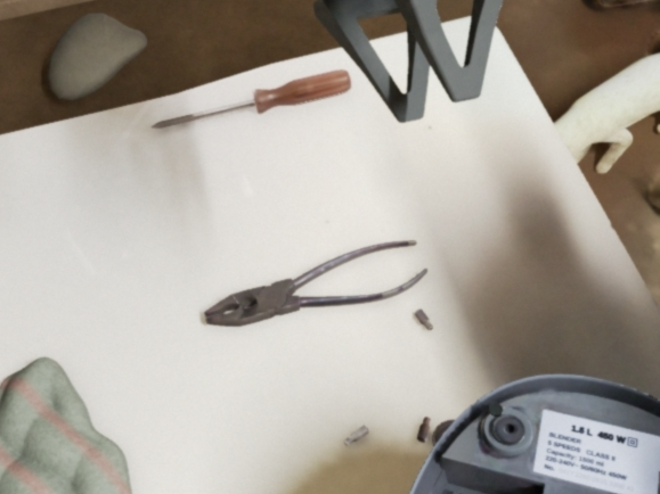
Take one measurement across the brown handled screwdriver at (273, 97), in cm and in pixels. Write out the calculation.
Actual size ≈ 18.8 cm
Endpoints: (151, 127), (350, 79)
Size in the image = √((350 - 151)² + (127 - 79)²) = 205 px
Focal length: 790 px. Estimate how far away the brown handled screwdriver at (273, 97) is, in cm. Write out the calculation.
Distance from the camera = focal length × actual size / size in the image = 790 × 18.8 / 205 = 72.4 cm
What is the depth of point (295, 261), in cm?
65.1
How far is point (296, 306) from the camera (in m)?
0.62
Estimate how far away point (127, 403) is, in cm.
59.5
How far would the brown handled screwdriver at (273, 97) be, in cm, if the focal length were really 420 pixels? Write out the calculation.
Distance from the camera = focal length × actual size / size in the image = 420 × 18.8 / 205 = 38.5 cm
